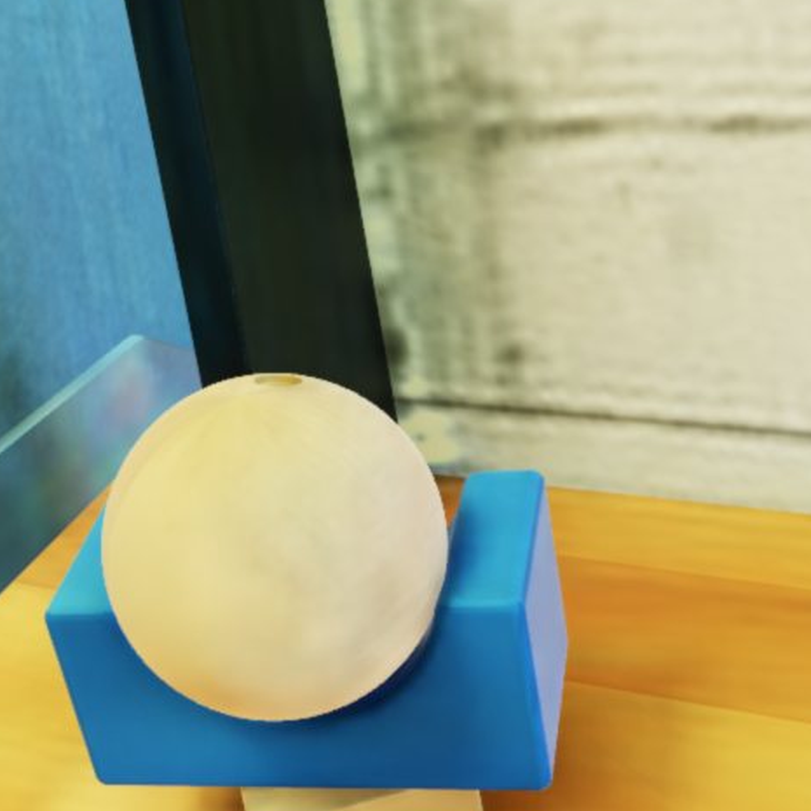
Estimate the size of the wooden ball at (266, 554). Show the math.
Physical size ≈ 4.0 cm
Endpoints: (151, 669), (397, 424)
Apparent size = √((397 − 151)² + (669 − 424)²) = 347 px
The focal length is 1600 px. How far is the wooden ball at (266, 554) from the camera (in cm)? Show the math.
Distance from the camera = focal length × physical size / apparent size = 1600 × 4.0 / 347 = 18.4 cm
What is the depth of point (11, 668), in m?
0.27
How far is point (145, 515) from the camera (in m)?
0.18
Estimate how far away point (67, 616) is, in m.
0.20
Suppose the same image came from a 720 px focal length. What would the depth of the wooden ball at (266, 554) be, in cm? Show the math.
Distance from the camera = focal length × physical size / apparent size = 720 × 4.0 / 347 = 8.3 cm
